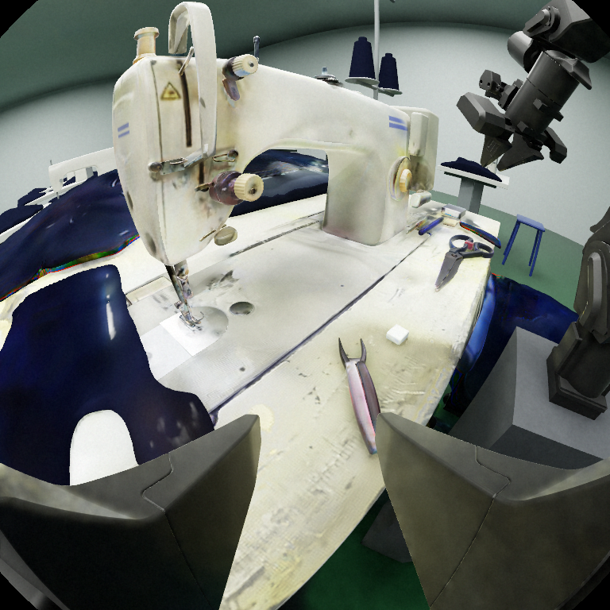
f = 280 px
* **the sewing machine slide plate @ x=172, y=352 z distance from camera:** 0.219 m
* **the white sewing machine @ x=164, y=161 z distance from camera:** 0.133 m
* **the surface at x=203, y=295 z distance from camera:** 0.290 m
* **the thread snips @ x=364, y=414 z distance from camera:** 0.163 m
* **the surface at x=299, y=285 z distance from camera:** 0.307 m
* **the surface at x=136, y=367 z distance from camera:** 0.193 m
